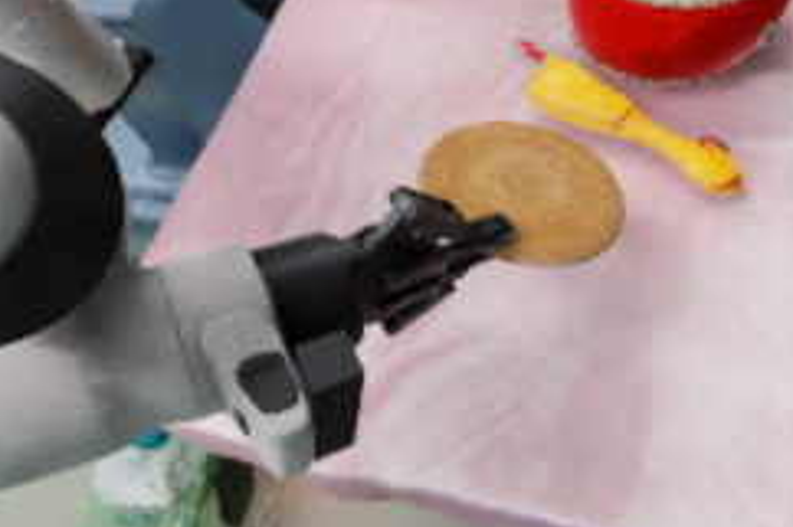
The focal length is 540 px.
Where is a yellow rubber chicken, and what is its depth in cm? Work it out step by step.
Location: (719, 178)
Opposite edges: (534, 75), (743, 179)
Span in pixels = √((743 - 534)² + (179 - 75)²) = 233 px
Physical span ≈ 23.9 cm
Depth = focal length × physical span / span in pixels = 540 × 23.9 / 233 = 55.4 cm
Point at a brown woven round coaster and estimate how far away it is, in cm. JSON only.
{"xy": [483, 158], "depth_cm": 42.3}
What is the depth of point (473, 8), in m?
0.757
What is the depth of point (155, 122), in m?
1.083
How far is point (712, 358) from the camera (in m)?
0.470
